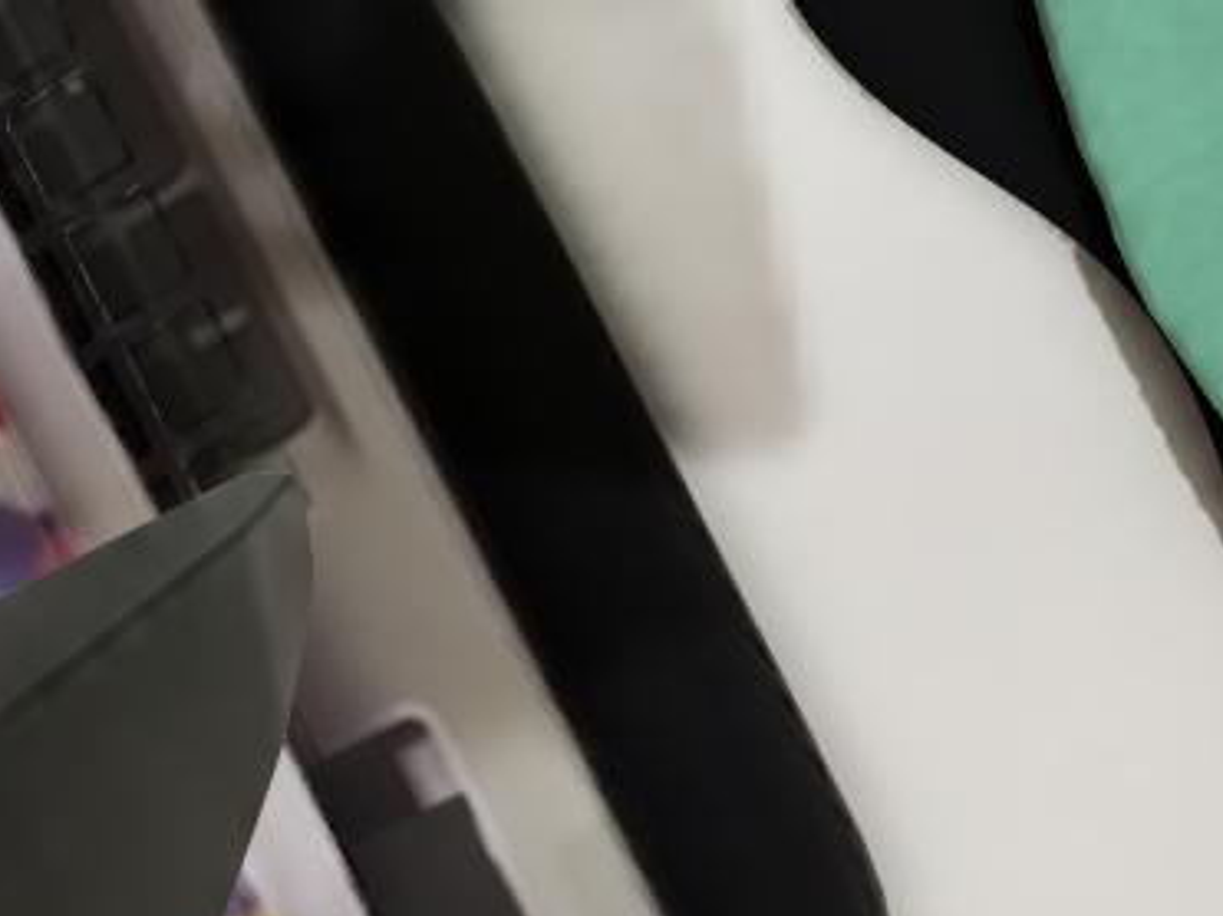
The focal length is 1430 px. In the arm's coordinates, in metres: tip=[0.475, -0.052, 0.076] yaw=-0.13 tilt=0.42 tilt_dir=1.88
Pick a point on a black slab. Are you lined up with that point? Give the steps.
Black slab: pixel (591, 482)
Spot straight below the gripper: (854, 444)
Error right in the image ≈ -0.039 m
Error up in the image ≈ -0.005 m
Image right, in the arm's axes = (cos(yaw), sin(yaw)) = (cos(-0.13), sin(-0.13)) = (0.992, -0.130)
Image up, in the arm's axes = (-sin(yaw), cos(yaw)) = (0.130, 0.992)
Move = error right · image right + error up · image up = -0.039 · (0.992, -0.130) + (-0.005) · (0.130, 0.992) = (-0.039, 0.000) m
New position = tip + move = (0.475, -0.052) + (-0.039, 0.000) = (0.436, -0.052) m
Length of the move = √((-0.039)² + 0.000²) = 0.039 m
Lined up (within 0.02 m)? 0.039 ≥ 0.02, so no
